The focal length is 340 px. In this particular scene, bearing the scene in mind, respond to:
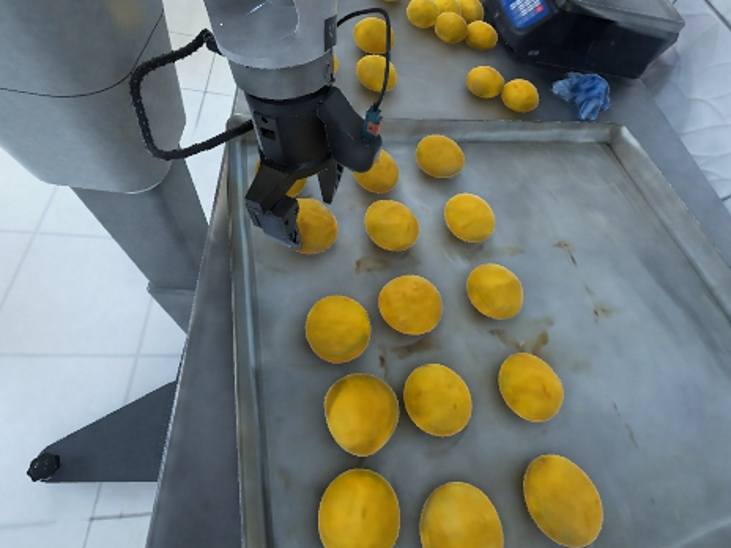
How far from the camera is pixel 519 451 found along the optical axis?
0.359m

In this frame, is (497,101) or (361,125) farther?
(497,101)

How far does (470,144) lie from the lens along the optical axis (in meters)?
0.561

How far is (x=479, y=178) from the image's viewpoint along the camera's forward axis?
52.8 centimetres

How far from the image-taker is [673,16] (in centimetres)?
66.6

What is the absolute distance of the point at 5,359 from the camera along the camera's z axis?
106.5 centimetres

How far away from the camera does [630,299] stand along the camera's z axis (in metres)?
0.481

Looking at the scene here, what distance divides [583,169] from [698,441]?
424mm

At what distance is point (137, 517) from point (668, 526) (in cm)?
120.8

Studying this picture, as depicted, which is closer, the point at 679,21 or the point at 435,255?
the point at 435,255

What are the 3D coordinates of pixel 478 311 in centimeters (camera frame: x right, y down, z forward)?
(13.9, 4.5, 42.3)

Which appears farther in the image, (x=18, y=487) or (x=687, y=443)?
(x=18, y=487)

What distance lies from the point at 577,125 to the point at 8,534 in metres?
1.643

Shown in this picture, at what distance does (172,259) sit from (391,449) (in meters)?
0.425

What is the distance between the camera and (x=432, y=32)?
0.701m

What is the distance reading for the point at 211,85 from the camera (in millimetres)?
1733

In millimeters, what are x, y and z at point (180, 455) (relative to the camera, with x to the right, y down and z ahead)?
(-161, 158, 302)
